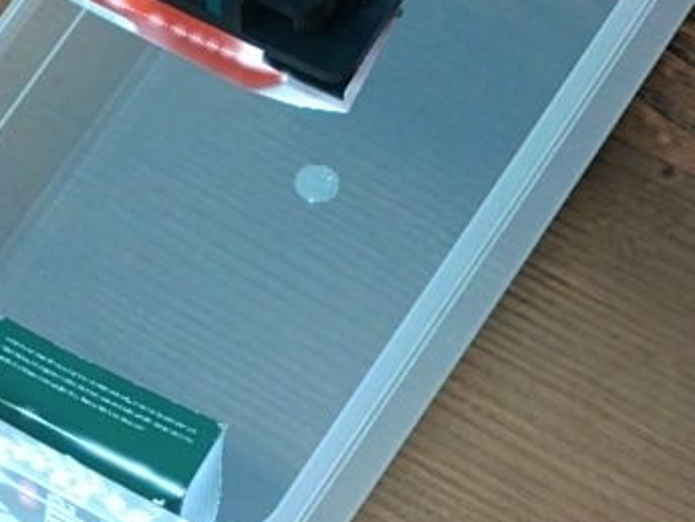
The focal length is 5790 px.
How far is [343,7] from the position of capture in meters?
1.241

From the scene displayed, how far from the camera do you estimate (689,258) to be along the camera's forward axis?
4.976 feet

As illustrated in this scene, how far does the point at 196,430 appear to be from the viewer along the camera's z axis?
55.22 inches

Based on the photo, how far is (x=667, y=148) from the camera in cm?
153.4

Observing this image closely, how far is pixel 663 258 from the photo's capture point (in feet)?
4.973

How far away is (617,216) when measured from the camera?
1521 mm

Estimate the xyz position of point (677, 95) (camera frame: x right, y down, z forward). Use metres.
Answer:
(0.088, -0.044, 1.542)

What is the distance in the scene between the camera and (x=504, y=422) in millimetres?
1487

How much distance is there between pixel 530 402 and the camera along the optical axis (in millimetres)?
1491

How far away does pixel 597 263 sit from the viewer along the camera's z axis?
151.4 centimetres
